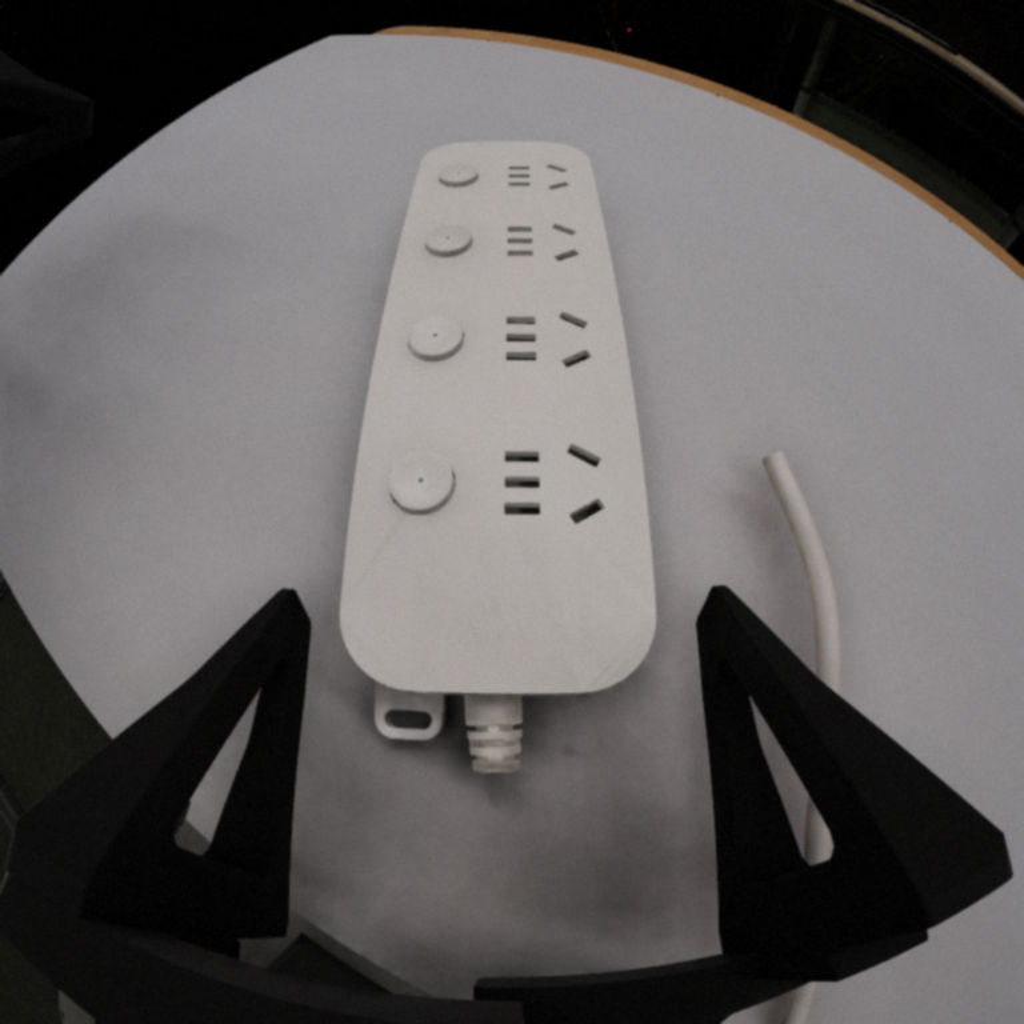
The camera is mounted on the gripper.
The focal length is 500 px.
**Question:** Tell me the distance between the camera and the white power strip seen at 498,415. A rough figure will do. Reply in plain English.
**Answer:** Seen from the camera, the white power strip seen at 498,415 lies at a depth of 12 centimetres.

**Question:** gripper aperture needed for the white power strip seen at 498,415? A rough figure will do. Reply in plain English.
**Answer:** To fit around the white power strip seen at 498,415, the fingers should spread 7 centimetres.

